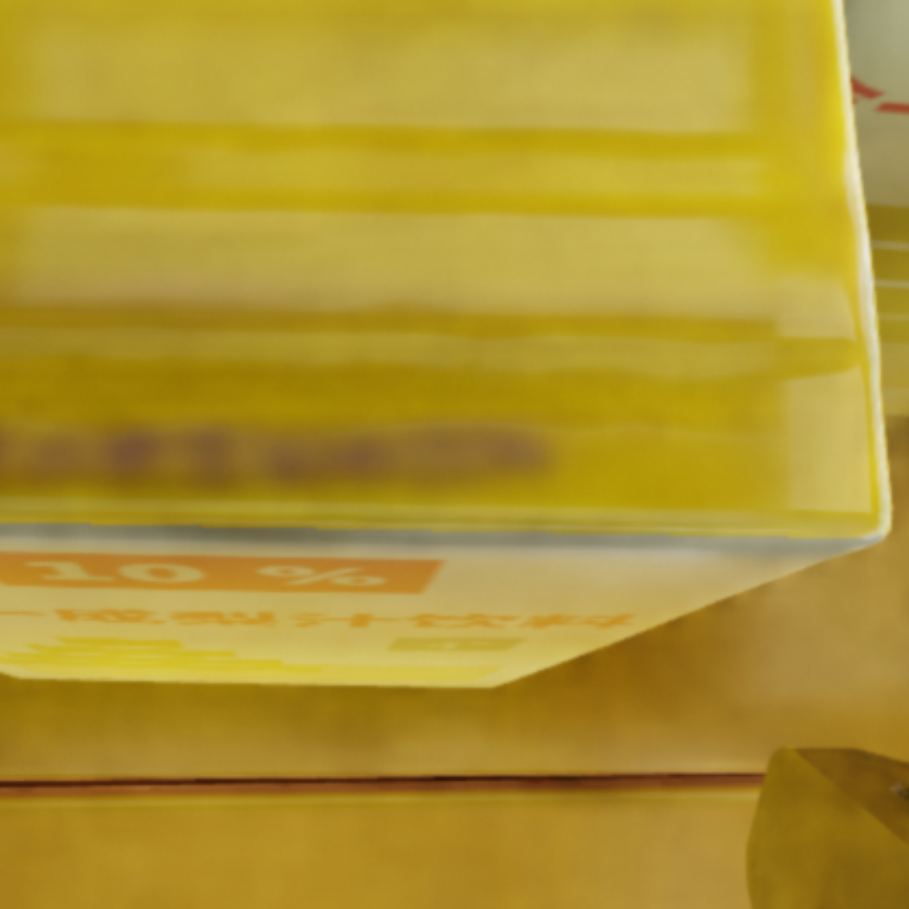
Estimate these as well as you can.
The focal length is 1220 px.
- the spot at <745, 604> left or right of hand: Right.
- approach-axis distance from fingertips to the spot at <745, 604>: 6.1 cm.
